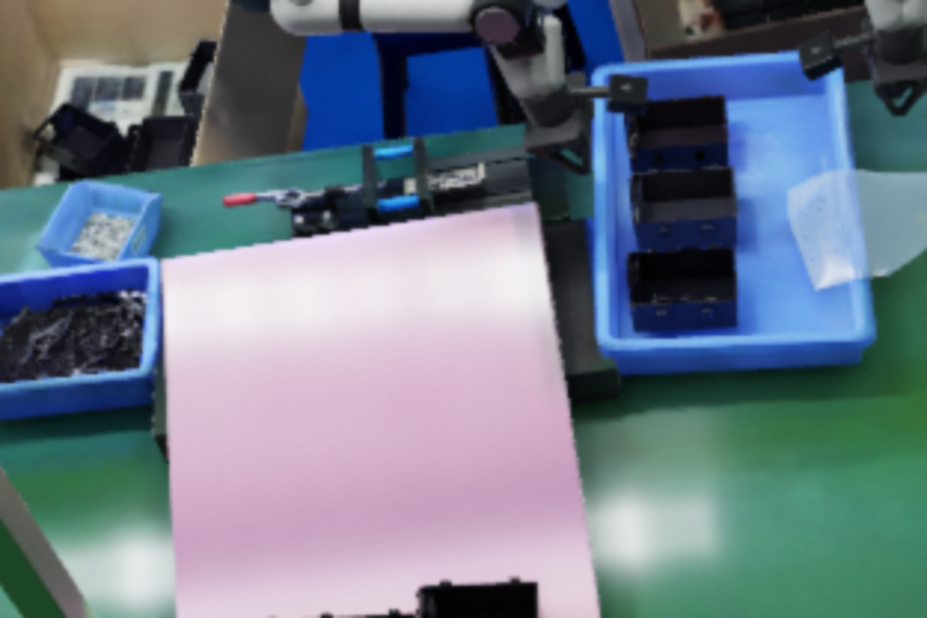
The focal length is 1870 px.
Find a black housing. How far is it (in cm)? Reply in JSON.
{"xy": [84, 132], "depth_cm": 305.0}
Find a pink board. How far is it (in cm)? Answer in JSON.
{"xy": [378, 429], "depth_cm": 207.3}
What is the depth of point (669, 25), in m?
3.307
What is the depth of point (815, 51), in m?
2.065
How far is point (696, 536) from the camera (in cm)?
201.2
